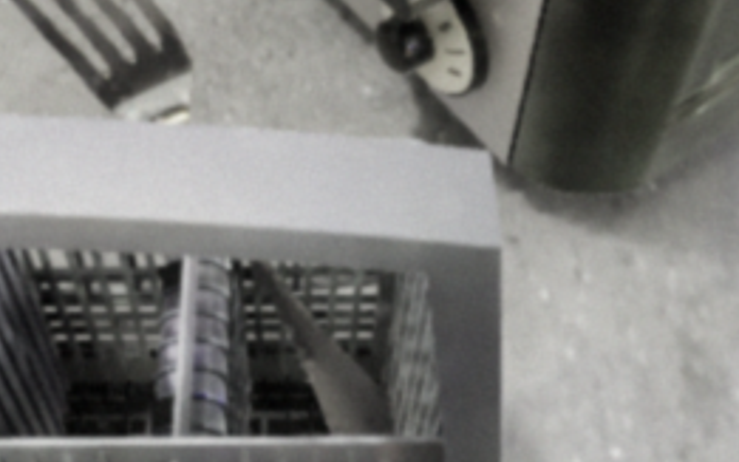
1. Can you tell me whether the fork at (162, 89) or point (587, 423) is closer to the camera?
The fork at (162, 89)
2. Out of point (80, 418) and point (233, 123), which is closer in?
Point (80, 418)
3. What is the distance between point (383, 412) and the fork at (162, 89), measured point to point? [inches]
5.2 inches
4. Give the depth of point (383, 412) relative to the camera. [inches]
13.9 inches
